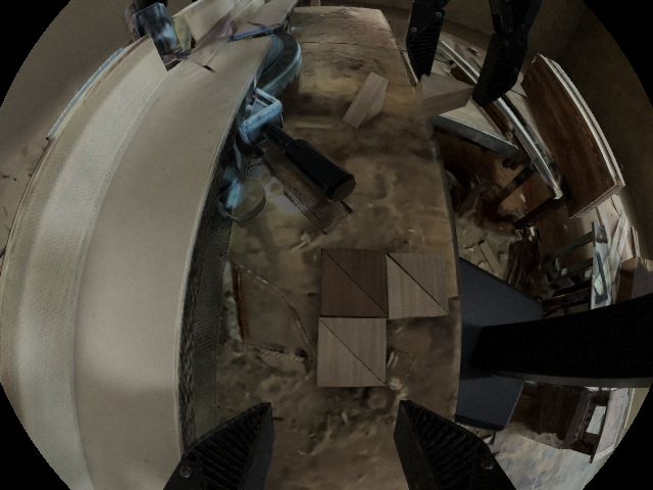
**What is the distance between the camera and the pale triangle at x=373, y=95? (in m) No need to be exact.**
0.24 meters

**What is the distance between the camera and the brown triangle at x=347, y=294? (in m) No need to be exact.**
0.17 meters

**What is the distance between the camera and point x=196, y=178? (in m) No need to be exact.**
0.14 meters

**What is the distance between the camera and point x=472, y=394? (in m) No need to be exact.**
0.63 meters

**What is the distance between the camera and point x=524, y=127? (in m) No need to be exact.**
0.76 meters

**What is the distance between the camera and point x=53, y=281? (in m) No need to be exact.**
0.09 meters

